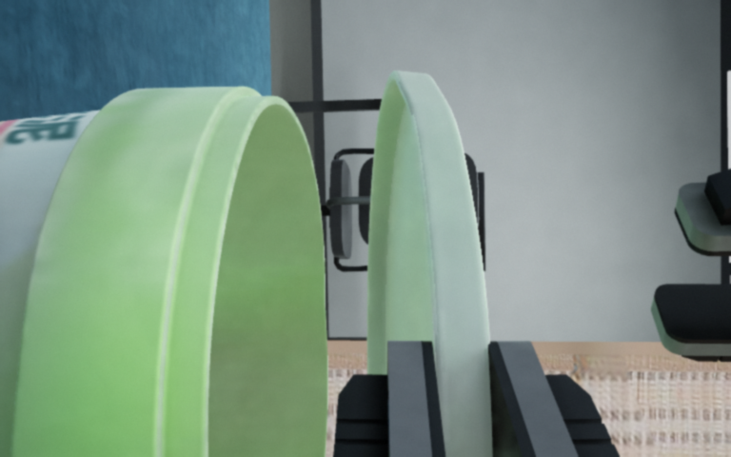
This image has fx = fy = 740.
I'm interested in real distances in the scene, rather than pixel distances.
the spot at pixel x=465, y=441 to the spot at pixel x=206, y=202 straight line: 5.9 cm
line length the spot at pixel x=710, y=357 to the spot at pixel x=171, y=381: 16.2 cm
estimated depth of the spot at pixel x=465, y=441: 10.6 cm
